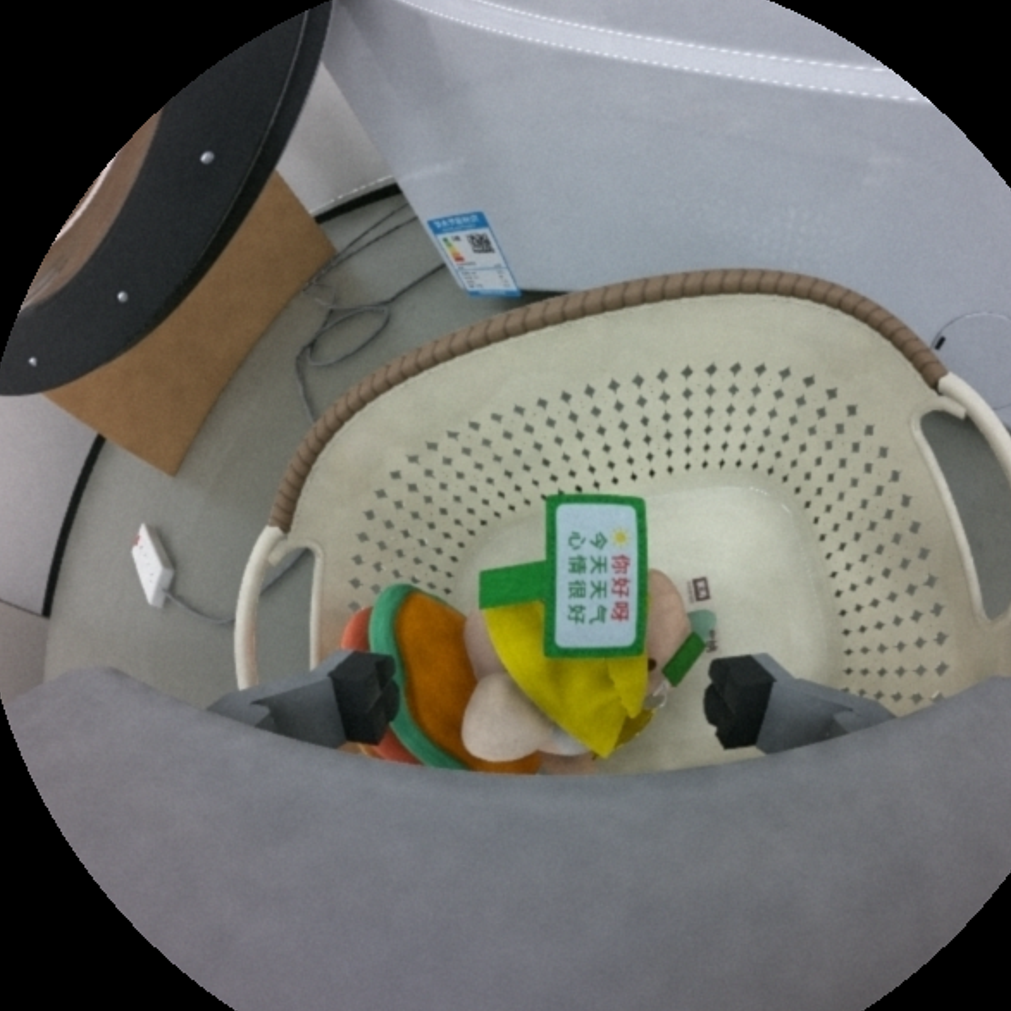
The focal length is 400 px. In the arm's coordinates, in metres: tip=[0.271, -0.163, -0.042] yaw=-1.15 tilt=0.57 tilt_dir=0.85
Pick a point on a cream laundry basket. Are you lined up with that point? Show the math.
Cream laundry basket: pixel (741, 539)
Going straight down, the gripper lands at: (585, 681)
Offset right in the picture ≈ 0.087 m
Offset up in the picture ≈ 0.083 m
Picture right, in the arm's axes = (cos(yaw), sin(yaw)) = (cos(-1.15), sin(-1.15)) = (0.408, -0.913)
Picture up, in the arm's axes = (-sin(yaw), cos(yaw)) = (0.913, 0.408)
Move = offset right × picture right + offset up × picture up = 0.087 × (0.408, -0.913) + 0.083 × (0.913, 0.408) = (0.111, -0.046) m
Goal = tip + move = (0.271, -0.163) + (0.111, -0.046) = (0.382, -0.209) m
Distance to move = √(0.111² + (-0.046)²) = 0.120 m
Lined up (within 0.02 m)? 0.120 ≥ 0.02, so no
